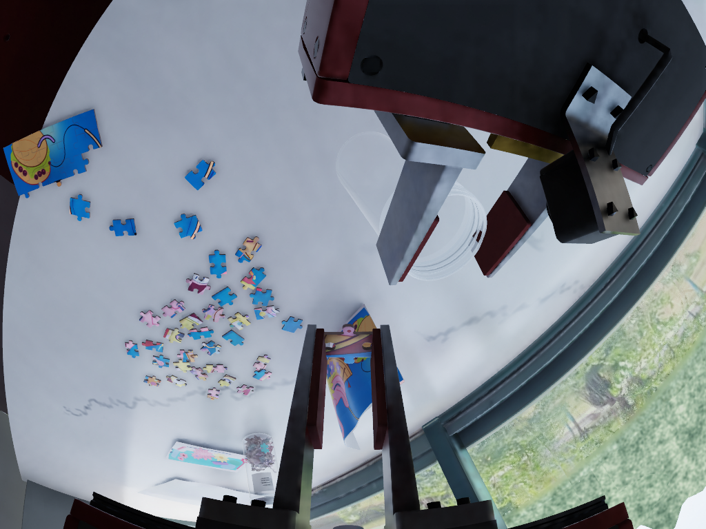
**To get my fingers lined up with the clear jar near (252, 445), which way and how far do I move sideways?**
I need to move sideways to line up with the clear jar near (252, 445), and the move is 15.5 cm left.

**How much does the wrist need to advance for the fingertips to be even with the clear jar near (252, 445)?**
Only counting the approach direction, the clear jar near (252, 445) is forward of the fingertip plane by 8.9 cm.

